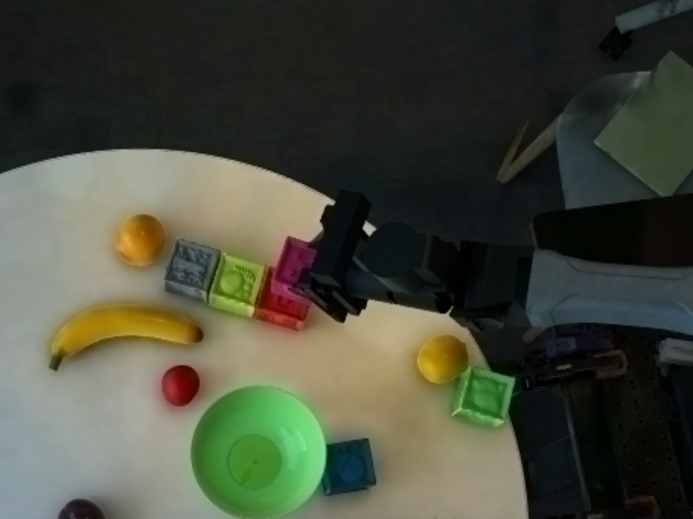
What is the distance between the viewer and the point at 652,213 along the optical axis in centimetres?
164.7

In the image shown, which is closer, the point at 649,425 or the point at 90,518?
the point at 90,518

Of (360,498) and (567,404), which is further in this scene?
(567,404)

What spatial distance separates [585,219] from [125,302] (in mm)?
598

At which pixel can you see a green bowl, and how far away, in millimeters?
(255, 436), 1470 millimeters

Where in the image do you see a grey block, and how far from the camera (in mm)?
[186, 264], 1467 mm

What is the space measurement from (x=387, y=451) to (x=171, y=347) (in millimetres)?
286

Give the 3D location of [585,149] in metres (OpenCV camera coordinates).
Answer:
(0.435, -0.199, 2.318)

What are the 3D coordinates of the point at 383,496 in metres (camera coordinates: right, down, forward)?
(0.043, 0.280, 1.471)

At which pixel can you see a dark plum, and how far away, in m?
(79,513), 1.374 m

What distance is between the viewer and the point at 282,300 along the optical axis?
147.2 cm

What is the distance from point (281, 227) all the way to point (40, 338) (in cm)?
32.2

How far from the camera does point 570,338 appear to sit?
153.8 cm

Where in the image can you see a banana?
(145,318)

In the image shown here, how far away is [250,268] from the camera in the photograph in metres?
1.477

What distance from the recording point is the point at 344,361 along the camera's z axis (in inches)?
59.50

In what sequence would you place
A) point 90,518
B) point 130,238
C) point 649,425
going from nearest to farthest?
1. point 90,518
2. point 130,238
3. point 649,425

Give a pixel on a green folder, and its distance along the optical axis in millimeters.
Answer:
[657,146], 2321 millimeters

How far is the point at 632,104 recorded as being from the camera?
2339 millimetres

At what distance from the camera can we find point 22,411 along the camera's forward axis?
1450 millimetres

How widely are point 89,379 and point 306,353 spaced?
0.859ft

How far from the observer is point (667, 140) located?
2327 mm

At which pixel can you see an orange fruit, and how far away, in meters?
(140, 242), 1.465 meters
